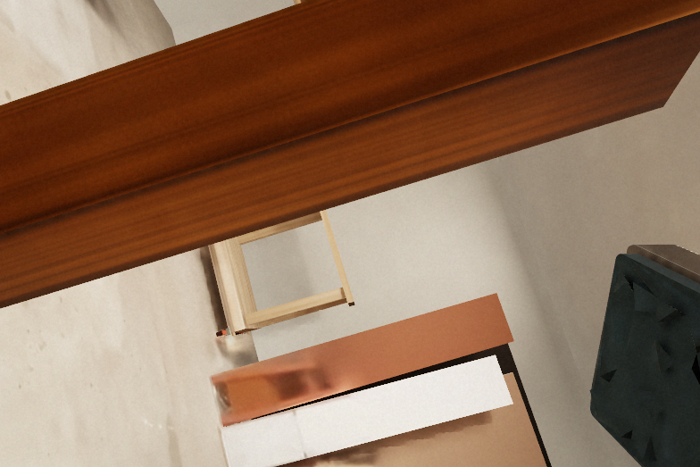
(1) How much higher or lower than the tool line is the brown wooden post at [361, 84], as seen by the wrist camera? Give it in millimetres. Number only. Count up as positive.
Solution: 28
(2) what sideways move puts the gripper in line with the brown wooden post at [361, 84]? Give it in millimetres. Number only. Positive means right.
Solution: 27
(3) How far in front of the tool tip does the brown wooden post at [361, 84] sit along the tool axis, ignoring sideways offset? Give it in millimetres. Number only.
Solution: 84
(4) I'm aiming for the spot at pixel [136, 226]: left or right from here?
Solution: left
(5) How far ahead of the fingertips, along the approach axis, is the spot at pixel [136, 226]? Give it in millimetres. Number only.
Solution: 93
